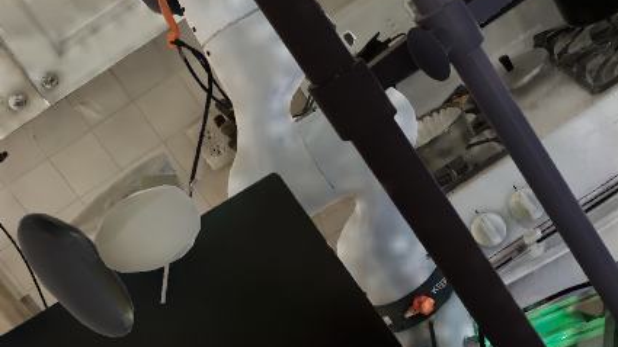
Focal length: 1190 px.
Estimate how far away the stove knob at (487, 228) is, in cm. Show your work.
Physical size ~ 5.8 cm
Edge pixels: (476, 217), (501, 242)
Size in pixels = sqrt((501 - 476)**2 + (242 - 217)**2) = 35 px
Distance = focal length * physical size / size in pixels = 1190 * 5.8 / 35 = 197.2 cm
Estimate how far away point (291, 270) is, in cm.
118.0
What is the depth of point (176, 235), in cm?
101.8
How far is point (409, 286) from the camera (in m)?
1.487
